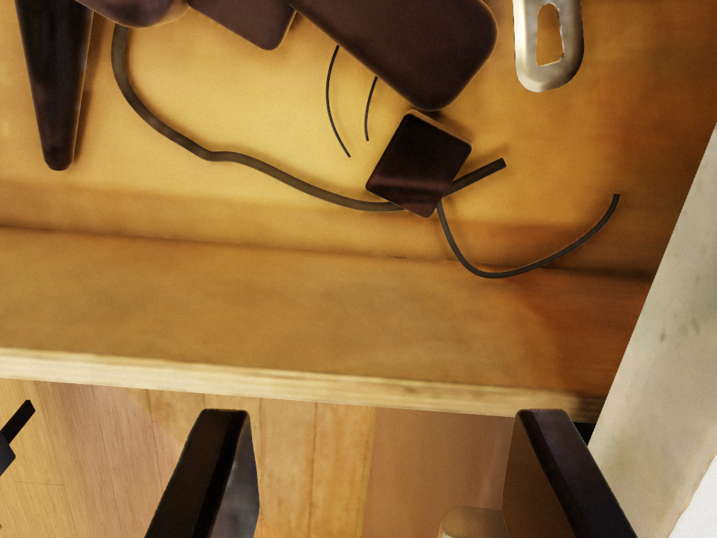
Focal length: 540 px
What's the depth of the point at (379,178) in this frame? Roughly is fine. Close to 21 cm.
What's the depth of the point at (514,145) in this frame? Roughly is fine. Close to 22 cm.
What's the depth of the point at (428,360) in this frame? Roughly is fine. Close to 18 cm.
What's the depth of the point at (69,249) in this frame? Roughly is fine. Close to 23 cm.
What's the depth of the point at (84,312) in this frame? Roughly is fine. Close to 19 cm.
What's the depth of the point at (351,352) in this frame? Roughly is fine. Close to 18 cm.
